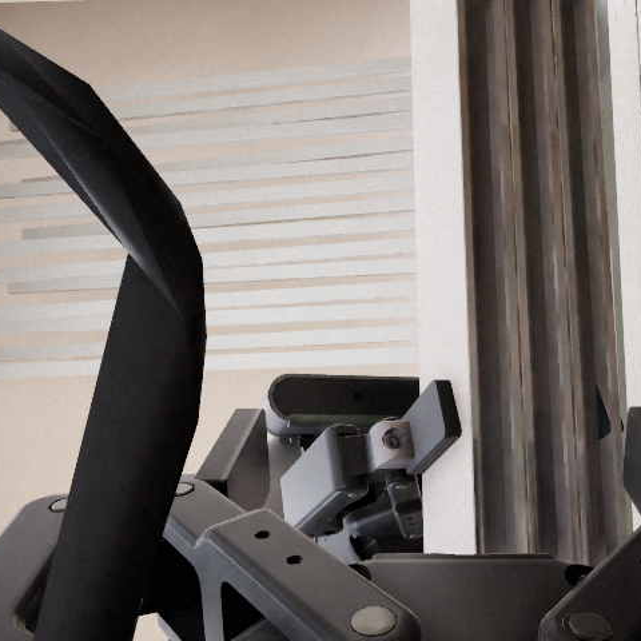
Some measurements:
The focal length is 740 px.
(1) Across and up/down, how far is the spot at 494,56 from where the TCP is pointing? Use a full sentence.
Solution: To point right at the spot at 494,56, I need to shift 2.4 cm to the right and 10.0 cm up.
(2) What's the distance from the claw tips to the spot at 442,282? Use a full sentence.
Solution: From the fingertips, the distance to the spot at 442,282 comes to 9.1 cm.
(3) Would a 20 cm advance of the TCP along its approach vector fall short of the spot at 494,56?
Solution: No.
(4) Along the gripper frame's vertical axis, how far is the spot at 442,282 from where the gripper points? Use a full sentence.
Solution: The up/down offset of the spot at 442,282 from the tool axis, in the gripper frame, is 1.9 cm up.
